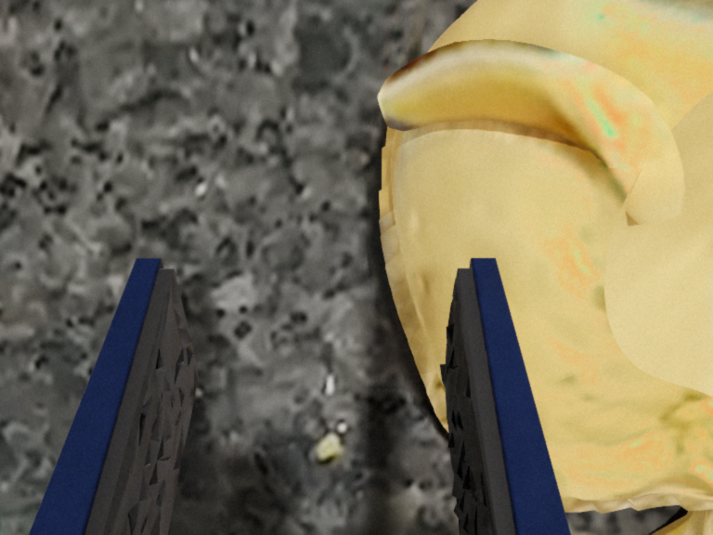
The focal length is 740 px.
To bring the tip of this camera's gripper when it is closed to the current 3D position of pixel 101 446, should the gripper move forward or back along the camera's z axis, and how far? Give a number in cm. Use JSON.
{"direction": "back", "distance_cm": 3.2}

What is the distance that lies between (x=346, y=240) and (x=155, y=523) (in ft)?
0.403

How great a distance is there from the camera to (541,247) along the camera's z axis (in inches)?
5.22

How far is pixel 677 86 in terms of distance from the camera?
11.6 centimetres

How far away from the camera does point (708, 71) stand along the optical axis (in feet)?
0.378

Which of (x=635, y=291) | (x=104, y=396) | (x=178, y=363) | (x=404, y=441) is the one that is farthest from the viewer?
(x=404, y=441)

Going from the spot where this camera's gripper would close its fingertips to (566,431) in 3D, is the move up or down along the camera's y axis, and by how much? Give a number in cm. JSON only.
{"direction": "down", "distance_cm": 2.4}

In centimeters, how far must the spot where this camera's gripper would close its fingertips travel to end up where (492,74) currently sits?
5.1

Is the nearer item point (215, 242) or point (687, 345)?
point (687, 345)

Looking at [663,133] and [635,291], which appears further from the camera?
[635,291]

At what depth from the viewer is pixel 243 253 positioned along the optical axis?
21.3 cm

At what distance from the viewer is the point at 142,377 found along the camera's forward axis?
94mm

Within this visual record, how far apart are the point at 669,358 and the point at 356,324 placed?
0.088m

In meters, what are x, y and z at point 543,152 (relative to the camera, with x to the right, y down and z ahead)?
(0.032, -0.020, 0.127)

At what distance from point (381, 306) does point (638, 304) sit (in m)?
0.083

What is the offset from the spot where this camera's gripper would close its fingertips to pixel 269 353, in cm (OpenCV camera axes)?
(-1.9, 1.5, 9.2)

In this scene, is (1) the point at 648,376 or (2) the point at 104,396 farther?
(1) the point at 648,376

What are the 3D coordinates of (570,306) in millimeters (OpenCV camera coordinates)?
(39, 7, 135)

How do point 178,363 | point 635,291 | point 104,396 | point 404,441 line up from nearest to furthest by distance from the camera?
point 104,396
point 178,363
point 635,291
point 404,441

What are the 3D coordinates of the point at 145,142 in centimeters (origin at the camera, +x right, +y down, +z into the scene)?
(-6.2, -3.7, 21.7)

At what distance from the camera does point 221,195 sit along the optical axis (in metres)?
0.214

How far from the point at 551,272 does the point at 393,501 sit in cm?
9.8

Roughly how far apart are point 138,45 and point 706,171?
0.162 metres

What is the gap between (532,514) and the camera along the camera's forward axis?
0.080 m

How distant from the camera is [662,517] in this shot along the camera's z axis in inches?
7.87

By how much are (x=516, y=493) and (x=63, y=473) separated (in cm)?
5.1

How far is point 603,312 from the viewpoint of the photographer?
5.22 inches
